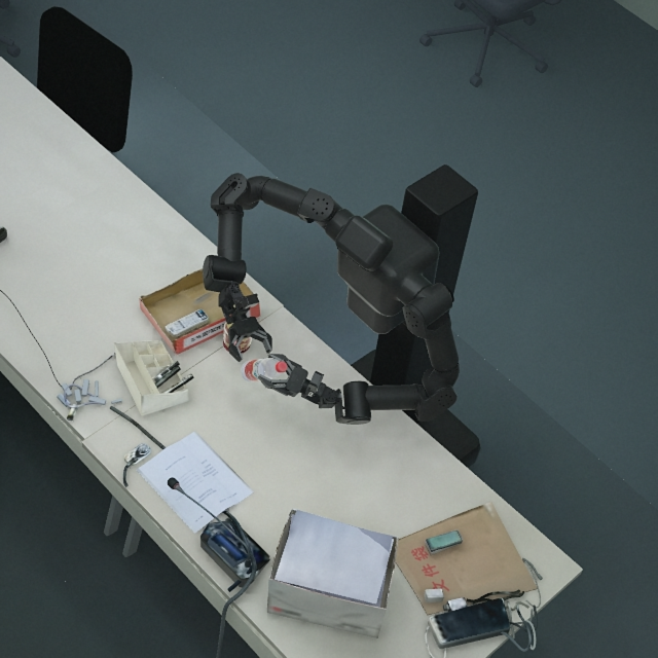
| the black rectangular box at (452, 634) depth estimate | 3.92 meters |
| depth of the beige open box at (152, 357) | 4.41 meters |
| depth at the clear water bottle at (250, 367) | 4.20 meters |
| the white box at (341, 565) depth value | 3.84 meters |
